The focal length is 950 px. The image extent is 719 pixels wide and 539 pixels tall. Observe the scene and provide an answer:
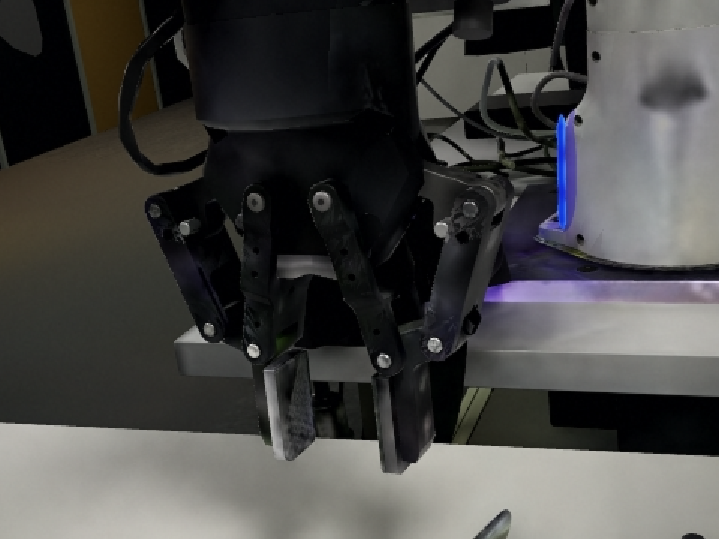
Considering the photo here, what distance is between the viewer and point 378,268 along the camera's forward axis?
0.334 metres

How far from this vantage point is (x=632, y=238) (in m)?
0.590

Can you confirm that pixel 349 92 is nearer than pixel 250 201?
Yes

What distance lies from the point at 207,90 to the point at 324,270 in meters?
0.071

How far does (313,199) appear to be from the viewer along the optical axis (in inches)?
11.98

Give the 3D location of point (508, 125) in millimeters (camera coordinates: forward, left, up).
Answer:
(1120, -176, 171)

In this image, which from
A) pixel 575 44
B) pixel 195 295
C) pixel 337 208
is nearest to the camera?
pixel 337 208

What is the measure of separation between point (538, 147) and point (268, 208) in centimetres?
76.3

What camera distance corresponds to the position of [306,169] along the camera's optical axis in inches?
12.35

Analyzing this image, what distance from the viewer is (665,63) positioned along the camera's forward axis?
1.827 feet

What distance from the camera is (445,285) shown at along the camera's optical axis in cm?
30.0

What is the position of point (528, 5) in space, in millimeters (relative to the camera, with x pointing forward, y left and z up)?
(370, -66, 103)

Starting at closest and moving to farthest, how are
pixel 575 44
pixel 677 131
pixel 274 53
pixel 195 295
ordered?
pixel 274 53 < pixel 195 295 < pixel 677 131 < pixel 575 44

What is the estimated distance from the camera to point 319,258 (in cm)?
32.0

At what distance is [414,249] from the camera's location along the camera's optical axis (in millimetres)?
548

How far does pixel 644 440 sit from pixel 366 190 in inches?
16.06

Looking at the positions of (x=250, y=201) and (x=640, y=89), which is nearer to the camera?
(x=250, y=201)

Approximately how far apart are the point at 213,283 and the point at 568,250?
0.347m

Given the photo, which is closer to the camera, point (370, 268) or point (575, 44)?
point (370, 268)

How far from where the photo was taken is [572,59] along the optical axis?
51.40 inches

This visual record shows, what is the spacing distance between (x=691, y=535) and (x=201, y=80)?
0.258 meters

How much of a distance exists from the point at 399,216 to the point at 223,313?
8.2 centimetres

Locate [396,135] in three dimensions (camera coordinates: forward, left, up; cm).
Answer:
(29.8, -1.2, 4.2)
